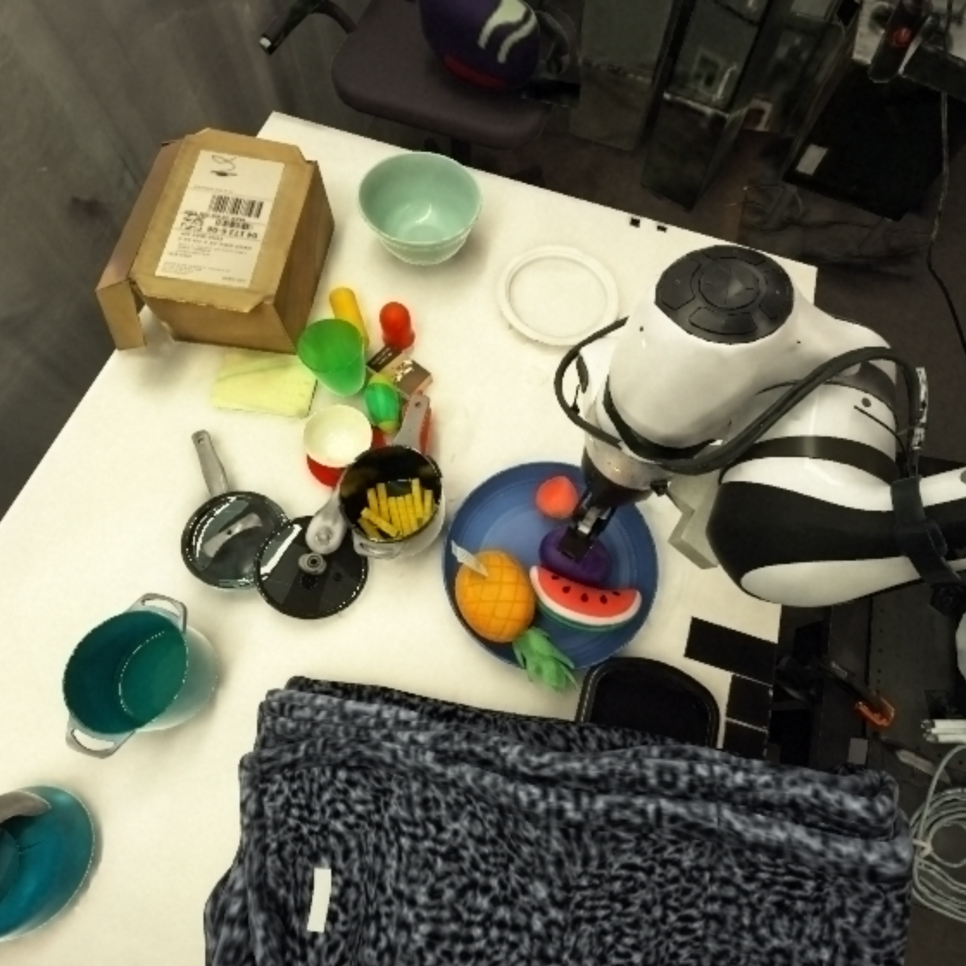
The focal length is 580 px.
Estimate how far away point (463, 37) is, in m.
1.13
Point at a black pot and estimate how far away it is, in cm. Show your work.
Location: (368, 471)
Edges: (340, 487), (441, 471)
Apparent size = √((441 − 340)² + (487 − 471)²) = 102 px
Physical size ≈ 11.3 cm
Depth = focal length × physical size / apparent size = 580 × 11.3 / 102 = 64.3 cm
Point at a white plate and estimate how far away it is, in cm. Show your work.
Location: (537, 306)
Edges: (497, 294), (618, 294)
Apparent size = 618 − 497 = 121 px
Physical size ≈ 17.6 cm
Depth = focal length × physical size / apparent size = 580 × 17.6 / 121 = 84.4 cm
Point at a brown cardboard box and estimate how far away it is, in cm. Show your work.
Location: (218, 216)
Edges: (191, 343), (250, 136)
Apparent size = √((250 − 191)² + (343 − 136)²) = 215 px
Physical size ≈ 28.2 cm
Depth = focal length × physical size / apparent size = 580 × 28.2 / 215 = 76.1 cm
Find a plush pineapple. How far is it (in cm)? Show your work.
Location: (494, 585)
Edges: (479, 634), (534, 606)
Apparent size = √((534 − 479)² + (634 − 606)²) = 62 px
Physical size ≈ 6.6 cm
Depth = focal length × physical size / apparent size = 580 × 6.6 / 62 = 61.7 cm
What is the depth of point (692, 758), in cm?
46.3
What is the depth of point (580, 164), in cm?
203.5
